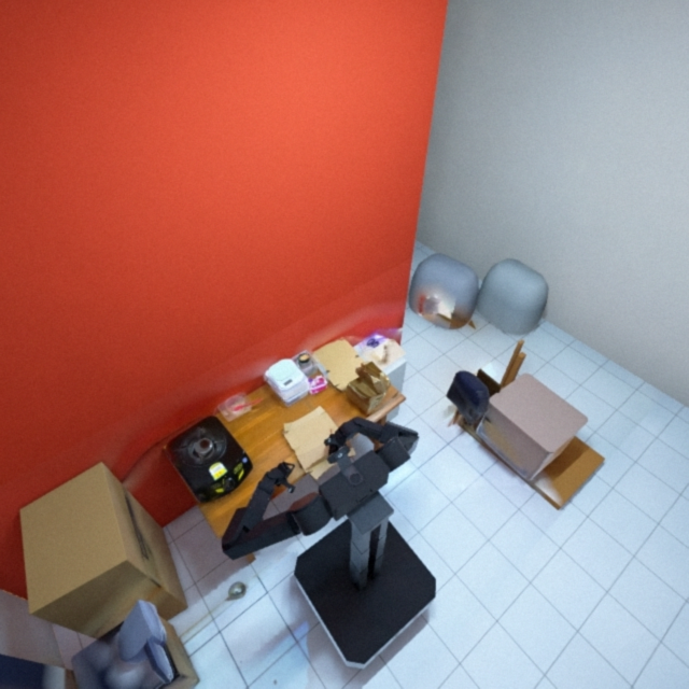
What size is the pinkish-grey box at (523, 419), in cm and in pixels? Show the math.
Actual size ~ 56.8 cm
Edge pixels: (495, 394), (560, 452)
Size in pixels = sqrt((560 - 495)**2 + (452 - 394)**2) = 87 px
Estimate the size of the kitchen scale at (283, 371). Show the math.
Actual size ~ 15.1 cm
Edge pixels: (276, 383), (294, 364)
Size in pixels = sqrt((294 - 276)**2 + (383 - 364)**2) = 26 px
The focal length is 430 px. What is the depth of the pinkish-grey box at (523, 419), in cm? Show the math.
Distance from the camera = focal length * actual size / size in pixels = 430 * 56.8 / 87 = 280.7 cm
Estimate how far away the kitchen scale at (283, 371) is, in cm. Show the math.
Distance from the camera = focal length * actual size / size in pixels = 430 * 15.1 / 26 = 249.7 cm
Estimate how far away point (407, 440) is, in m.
1.935
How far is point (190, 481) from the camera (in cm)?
205.6
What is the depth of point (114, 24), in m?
1.173
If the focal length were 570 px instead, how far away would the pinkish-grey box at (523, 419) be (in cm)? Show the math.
Distance from the camera = focal length * actual size / size in pixels = 570 * 56.8 / 87 = 372.1 cm
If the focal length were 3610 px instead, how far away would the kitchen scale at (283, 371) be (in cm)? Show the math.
Distance from the camera = focal length * actual size / size in pixels = 3610 * 15.1 / 26 = 2096.6 cm
